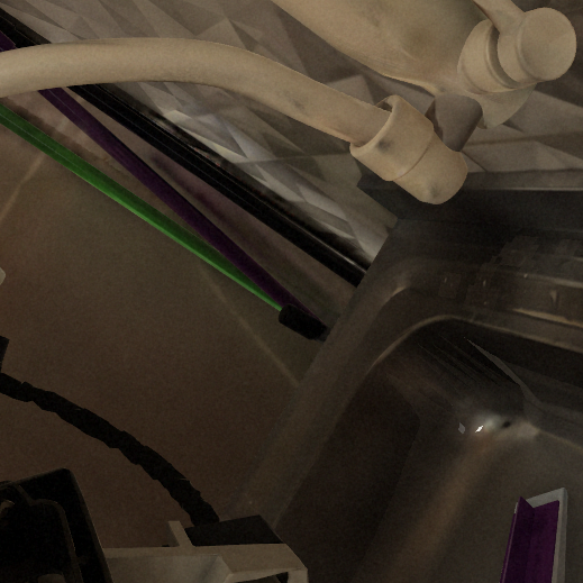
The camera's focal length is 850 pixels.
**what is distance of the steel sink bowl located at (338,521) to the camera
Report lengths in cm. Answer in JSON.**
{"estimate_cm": 73.1}

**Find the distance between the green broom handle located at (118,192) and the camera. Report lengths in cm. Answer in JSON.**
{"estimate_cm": 106.3}

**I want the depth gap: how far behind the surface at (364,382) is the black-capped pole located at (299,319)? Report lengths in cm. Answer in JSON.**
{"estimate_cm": 19.7}

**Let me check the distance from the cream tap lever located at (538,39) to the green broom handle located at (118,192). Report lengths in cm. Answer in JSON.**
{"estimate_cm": 81.9}

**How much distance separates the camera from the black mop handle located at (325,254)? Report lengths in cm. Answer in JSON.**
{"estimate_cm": 103.3}

